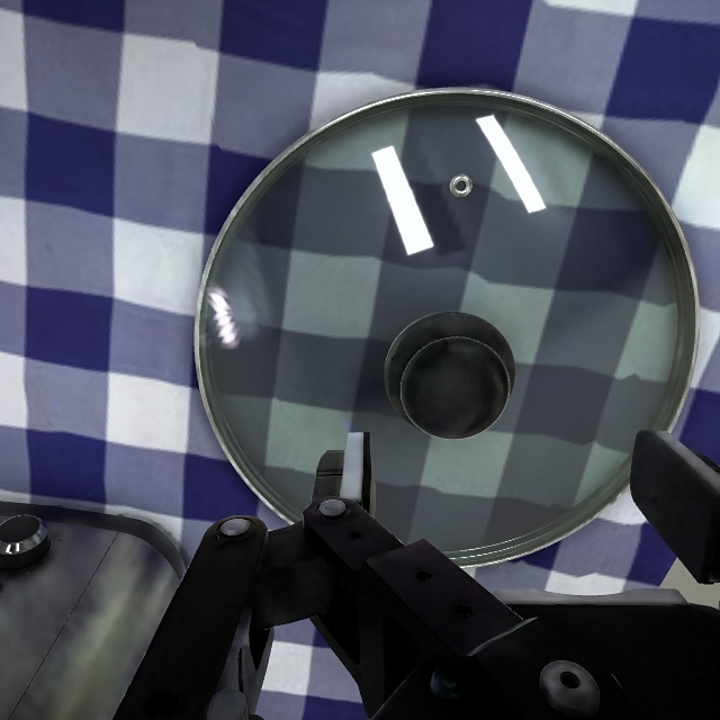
the spot at pixel <204, 561> distance to camera ... 0.100 m
which nearer the spot at pixel <160, 468> or the spot at pixel <72, 712> ... The spot at pixel <72, 712>
depth reading for the spot at pixel <480, 28> ... 0.250 m
